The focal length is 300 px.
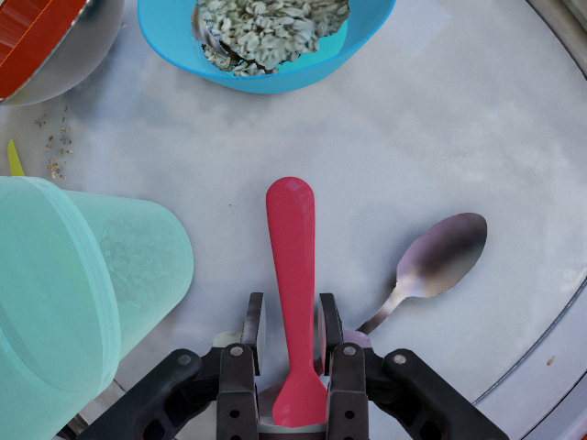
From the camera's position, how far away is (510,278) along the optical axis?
148 millimetres

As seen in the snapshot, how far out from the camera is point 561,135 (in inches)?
5.56

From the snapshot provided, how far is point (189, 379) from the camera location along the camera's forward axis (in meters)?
0.091

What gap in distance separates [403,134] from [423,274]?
0.074 m

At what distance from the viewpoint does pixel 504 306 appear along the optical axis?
0.490ft

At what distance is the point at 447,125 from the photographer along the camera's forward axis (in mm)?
143

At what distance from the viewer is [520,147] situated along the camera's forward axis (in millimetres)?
142

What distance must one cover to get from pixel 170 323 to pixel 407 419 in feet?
0.444

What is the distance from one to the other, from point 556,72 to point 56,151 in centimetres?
36.2

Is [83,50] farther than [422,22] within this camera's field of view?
No

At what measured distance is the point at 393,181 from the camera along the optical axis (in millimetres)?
146

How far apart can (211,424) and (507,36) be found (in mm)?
332

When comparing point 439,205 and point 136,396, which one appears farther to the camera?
point 439,205

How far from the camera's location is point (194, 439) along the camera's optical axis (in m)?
0.169

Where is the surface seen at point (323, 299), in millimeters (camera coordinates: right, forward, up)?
(14, 137, -37)

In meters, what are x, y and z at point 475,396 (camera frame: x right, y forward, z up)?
(0.127, 0.157, -0.123)

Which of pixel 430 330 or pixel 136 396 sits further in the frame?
pixel 430 330
